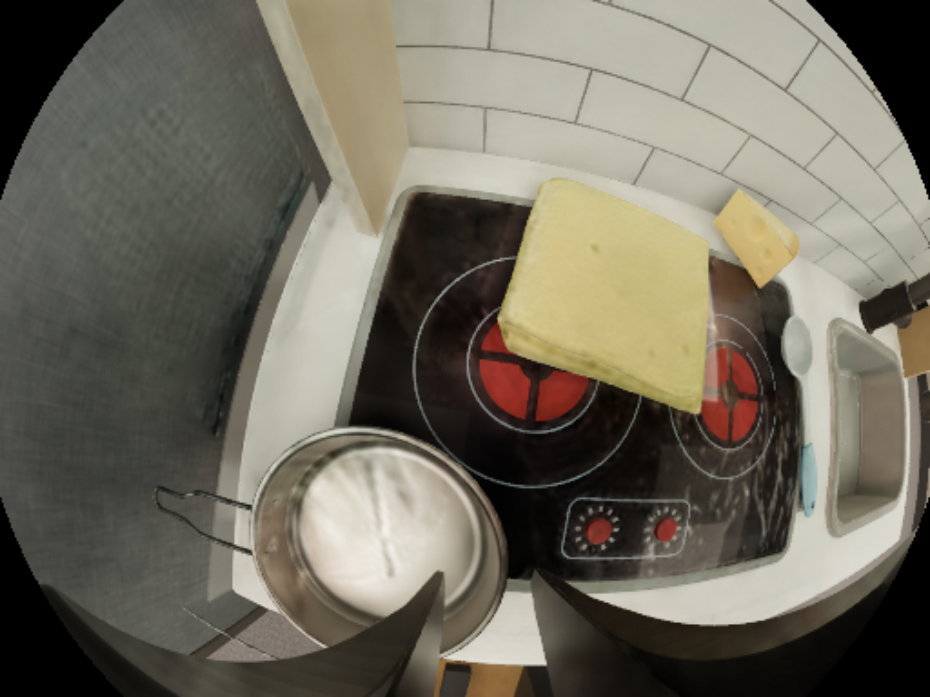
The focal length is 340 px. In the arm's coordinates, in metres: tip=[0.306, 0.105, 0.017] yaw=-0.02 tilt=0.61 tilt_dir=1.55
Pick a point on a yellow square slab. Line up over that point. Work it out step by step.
Yellow square slab: at (616, 293)
Going straight down, the gripper lands at: (485, 558)
Error right in the picture ≈ 0.063 m
Error up in the picture ≈ 0.116 m
Picture right, in the arm's axes = (cos(yaw), sin(yaw)) = (cos(-0.02), sin(-0.02)) = (1.000, -0.020)
Picture up, in the arm's axes = (-sin(yaw), cos(yaw)) = (0.020, 1.000)
Move = error right · picture right + error up · picture up = 0.063 · (1.000, -0.020) + 0.116 · (0.020, 1.000) = (0.065, 0.115) m
Target = tip + move = (0.306, 0.105) + (0.065, 0.115) = (0.371, 0.220) m
Length of the move = √(0.065² + 0.115²) = 0.132 m
Lined up to begin with (within 0.02 m)? 0.132 ≥ 0.02, so no
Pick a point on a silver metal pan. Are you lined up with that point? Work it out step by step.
Silver metal pan: at (369, 507)
Going straight down, the gripper lands at: (485, 558)
Error right in the picture ≈ -0.049 m
Error up in the picture ≈ 0.020 m
Picture right, in the arm's axes = (cos(yaw), sin(yaw)) = (cos(-0.02), sin(-0.02)) = (1.000, -0.020)
Picture up, in the arm's axes = (-sin(yaw), cos(yaw)) = (0.020, 1.000)
Move = error right · picture right + error up · picture up = -0.049 · (1.000, -0.020) + 0.020 · (0.020, 1.000) = (-0.049, 0.021) m
Target = tip + move = (0.306, 0.105) + (-0.049, 0.021) = (0.257, 0.126) m
Length of the move = √((-0.049)² + 0.021²) = 0.053 m
Lined up (within 0.02 m)? 0.053 ≥ 0.02, so no
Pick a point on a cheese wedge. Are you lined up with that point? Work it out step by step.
Cheese wedge: at (767, 235)
Going straight down, the gripper lands at: (485, 558)
Error right in the picture ≈ 0.173 m
Error up in the picture ≈ 0.154 m
Picture right, in the arm's axes = (cos(yaw), sin(yaw)) = (cos(-0.02), sin(-0.02)) = (1.000, -0.020)
Picture up, in the arm's axes = (-sin(yaw), cos(yaw)) = (0.020, 1.000)
Move = error right · picture right + error up · picture up = 0.173 · (1.000, -0.020) + 0.154 · (0.020, 1.000) = (0.176, 0.151) m
Target = tip + move = (0.306, 0.105) + (0.176, 0.151) = (0.482, 0.256) m
Length of the move = √(0.176² + 0.151²) = 0.232 m
Lined up (within 0.02 m)? 0.232 ≥ 0.02, so no
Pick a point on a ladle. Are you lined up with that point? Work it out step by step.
Ladle: at (801, 338)
Going straight down, the gripper lands at: (485, 558)
Error right in the picture ≈ 0.213 m
Error up in the picture ≈ 0.096 m
Picture right, in the arm's axes = (cos(yaw), sin(yaw)) = (cos(-0.02), sin(-0.02)) = (1.000, -0.020)
Picture up, in the arm's axes = (-sin(yaw), cos(yaw)) = (0.020, 1.000)
Move = error right · picture right + error up · picture up = 0.213 · (1.000, -0.020) + 0.096 · (0.020, 1.000) = (0.215, 0.092) m
Target = tip + move = (0.306, 0.105) + (0.215, 0.092) = (0.521, 0.197) m
Length of the move = √(0.215² + 0.092²) = 0.234 m
Lined up (within 0.02 m)? 0.234 ≥ 0.02, so no
